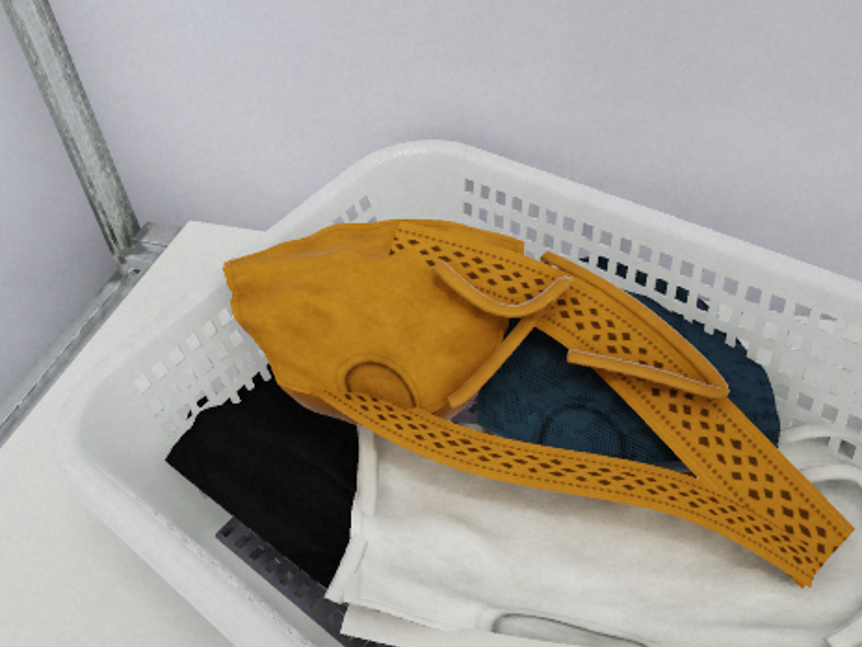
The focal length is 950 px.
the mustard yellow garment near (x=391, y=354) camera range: 15.7 in
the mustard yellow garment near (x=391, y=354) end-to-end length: 10.0 in
